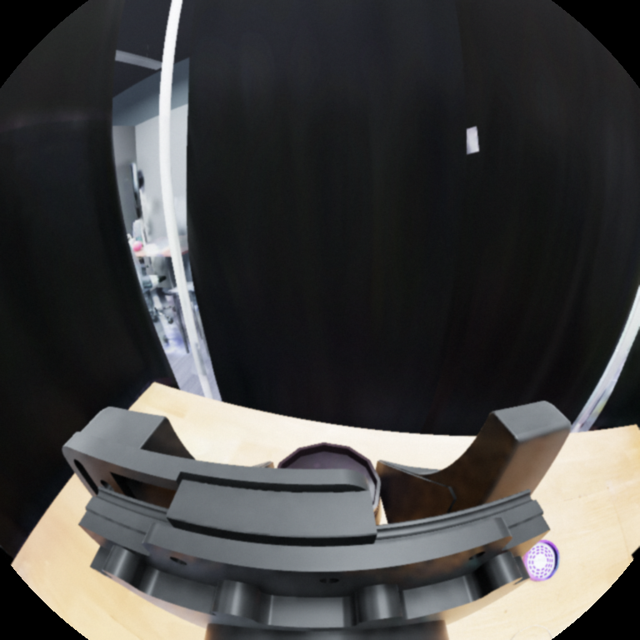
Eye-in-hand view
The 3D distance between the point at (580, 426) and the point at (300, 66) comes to one hundred twenty-one centimetres.
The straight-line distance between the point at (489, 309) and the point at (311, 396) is fifty-six centimetres.
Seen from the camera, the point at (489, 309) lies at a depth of fifty-six centimetres.
